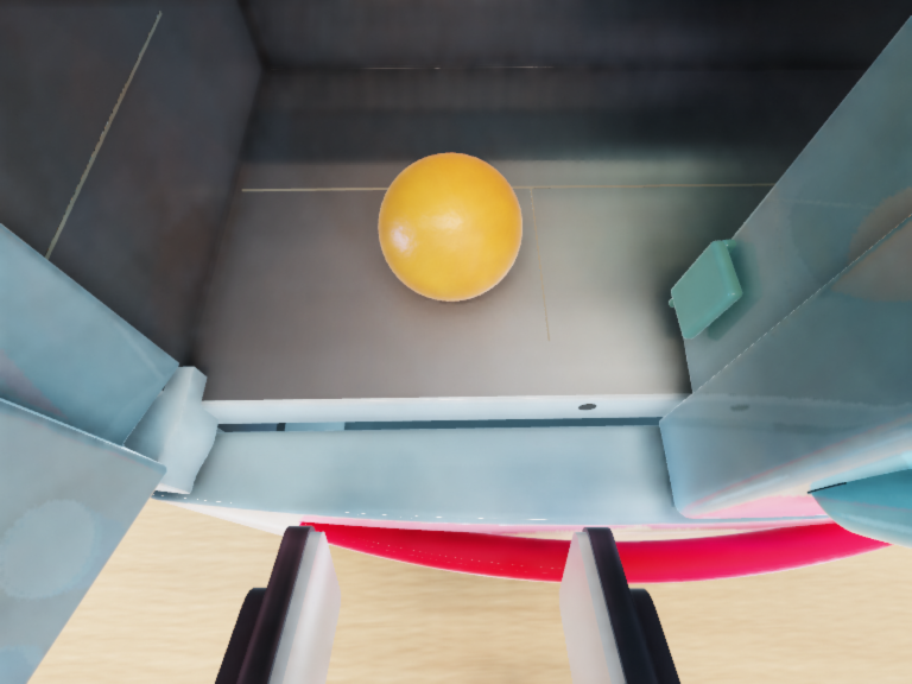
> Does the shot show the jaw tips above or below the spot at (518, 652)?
above
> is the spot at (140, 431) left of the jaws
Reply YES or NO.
YES
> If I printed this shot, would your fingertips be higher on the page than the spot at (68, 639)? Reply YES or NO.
YES
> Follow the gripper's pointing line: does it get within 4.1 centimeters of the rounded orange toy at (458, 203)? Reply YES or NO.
NO
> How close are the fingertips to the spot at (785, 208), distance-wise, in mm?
115 millimeters
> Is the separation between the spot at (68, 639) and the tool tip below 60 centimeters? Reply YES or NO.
YES
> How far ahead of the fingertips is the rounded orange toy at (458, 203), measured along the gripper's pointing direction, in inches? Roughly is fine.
3 inches
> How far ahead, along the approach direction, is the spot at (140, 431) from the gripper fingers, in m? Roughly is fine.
0.04 meters
